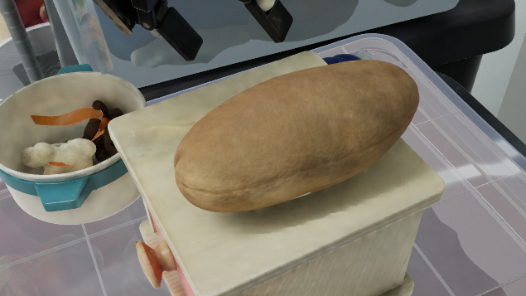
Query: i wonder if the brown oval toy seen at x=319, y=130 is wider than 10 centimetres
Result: no
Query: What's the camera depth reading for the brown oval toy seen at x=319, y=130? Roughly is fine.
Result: 28 centimetres
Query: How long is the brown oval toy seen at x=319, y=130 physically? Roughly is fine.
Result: 13 centimetres
